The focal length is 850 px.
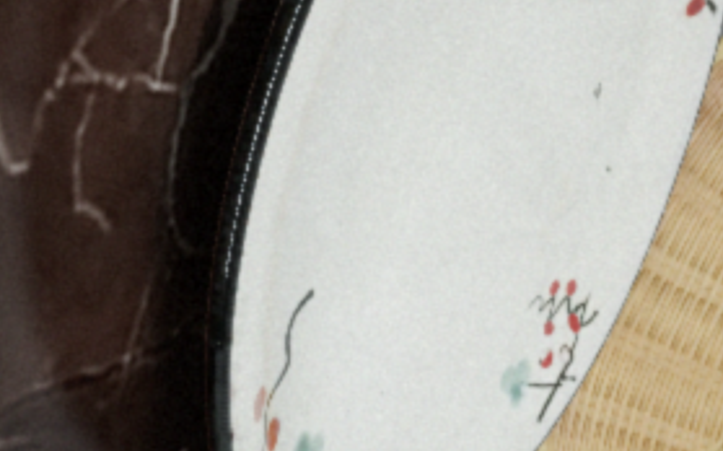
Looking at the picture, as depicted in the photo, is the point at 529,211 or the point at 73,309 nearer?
the point at 73,309

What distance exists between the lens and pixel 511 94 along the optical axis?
18.8 centimetres

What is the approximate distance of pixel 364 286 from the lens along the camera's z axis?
16.6 centimetres

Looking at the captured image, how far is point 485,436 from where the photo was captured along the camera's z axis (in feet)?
0.79

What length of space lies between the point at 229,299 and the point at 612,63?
15.5cm

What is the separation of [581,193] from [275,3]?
5.38 inches

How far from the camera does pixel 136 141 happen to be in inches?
4.75

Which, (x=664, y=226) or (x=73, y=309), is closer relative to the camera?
(x=73, y=309)

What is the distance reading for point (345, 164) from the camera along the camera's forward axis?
147 mm

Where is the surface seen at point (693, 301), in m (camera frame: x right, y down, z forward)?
(0.127, 0.030, 0.333)

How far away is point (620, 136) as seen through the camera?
252 mm

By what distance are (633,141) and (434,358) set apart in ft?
0.32

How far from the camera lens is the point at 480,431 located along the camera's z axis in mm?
238

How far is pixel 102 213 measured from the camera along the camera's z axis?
120 millimetres

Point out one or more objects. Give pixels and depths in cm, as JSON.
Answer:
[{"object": "cream plate", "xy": [444, 47], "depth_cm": 16.0}]

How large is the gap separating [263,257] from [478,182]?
7.3 centimetres

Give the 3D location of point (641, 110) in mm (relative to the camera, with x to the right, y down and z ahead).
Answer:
(80, -32, 253)
